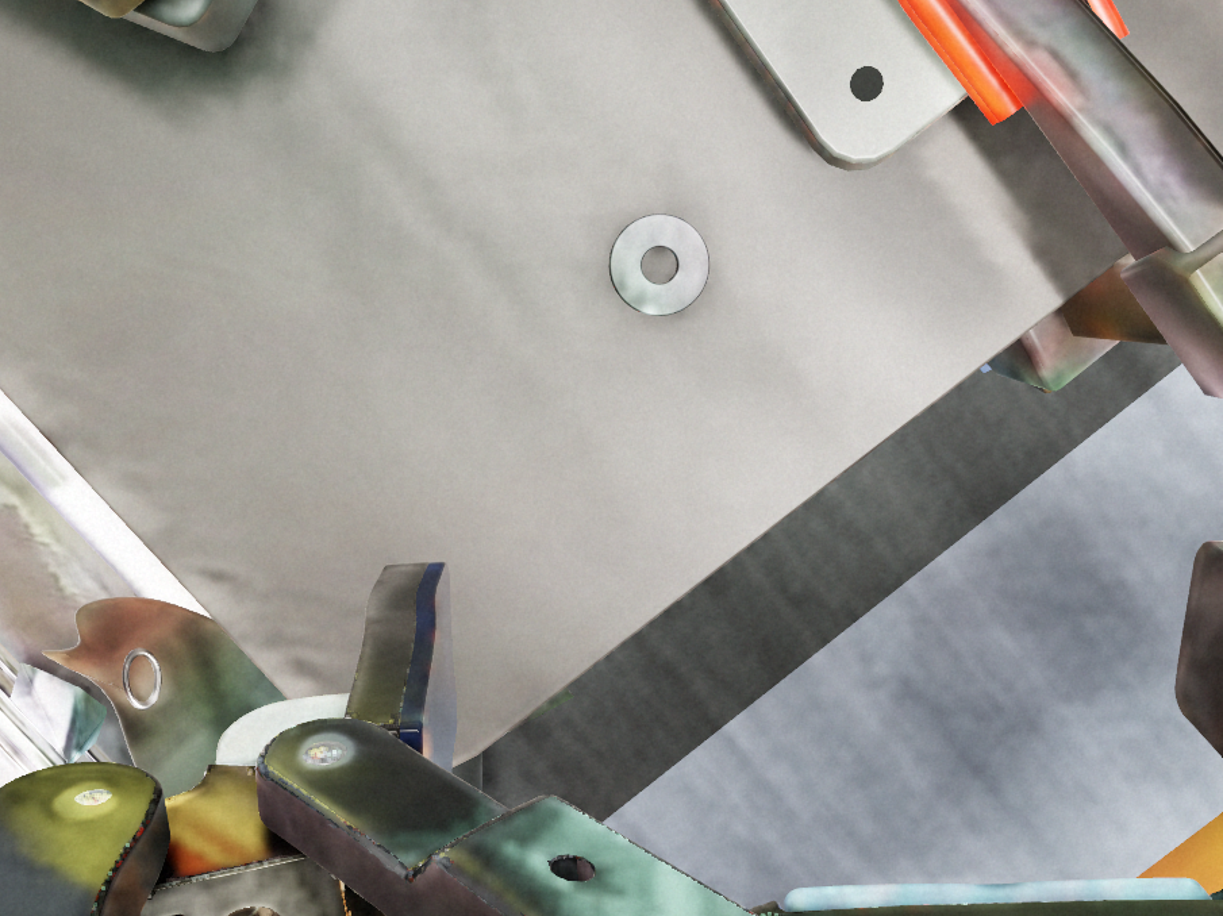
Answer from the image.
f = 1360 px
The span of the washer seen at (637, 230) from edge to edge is 1.9 cm.
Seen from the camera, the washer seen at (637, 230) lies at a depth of 25.6 cm.
